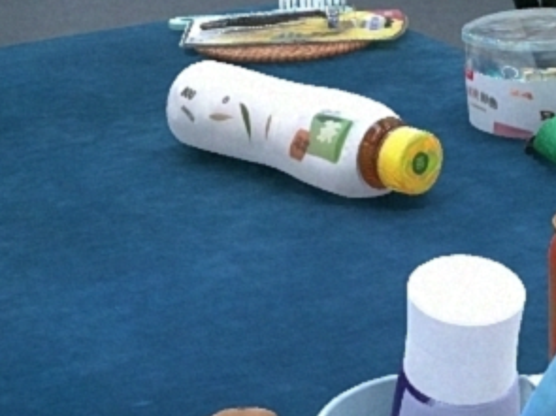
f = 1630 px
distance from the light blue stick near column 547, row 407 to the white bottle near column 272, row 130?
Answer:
570 mm
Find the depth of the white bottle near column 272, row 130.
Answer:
1056 mm
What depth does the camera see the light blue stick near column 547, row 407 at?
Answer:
504 mm
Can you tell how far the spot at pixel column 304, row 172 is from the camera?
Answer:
1041 mm
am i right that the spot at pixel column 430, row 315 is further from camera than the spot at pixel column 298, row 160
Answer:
no
